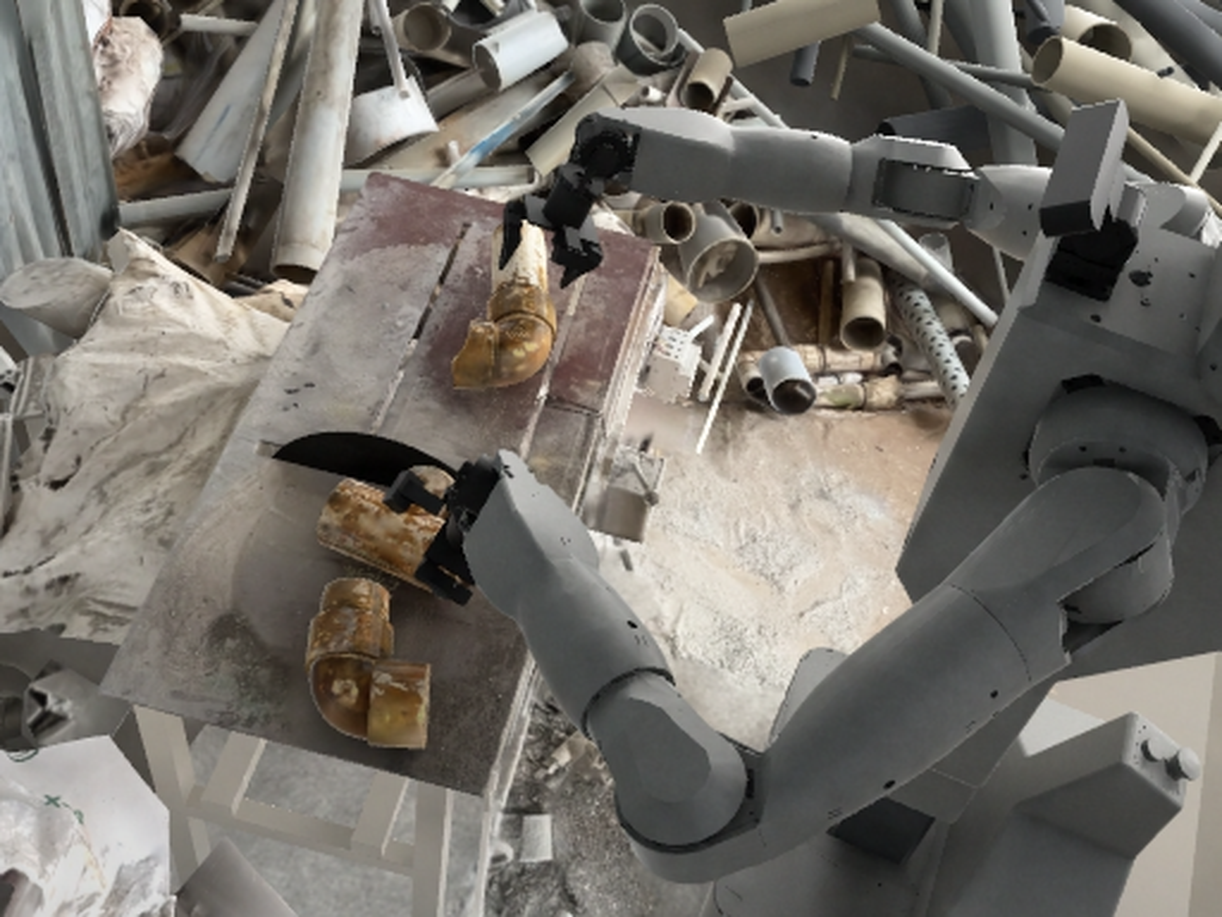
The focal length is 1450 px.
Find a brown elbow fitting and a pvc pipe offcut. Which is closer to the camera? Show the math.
Brown elbow fitting: pixel (344, 698), depth ≈ 154.6 cm
Pvc pipe offcut: pixel (729, 268), depth ≈ 316.6 cm
Comparison: 154.6 < 316.6
Closer to the camera: brown elbow fitting
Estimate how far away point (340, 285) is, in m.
2.04
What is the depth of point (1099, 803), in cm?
184.2
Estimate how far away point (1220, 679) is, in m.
2.67
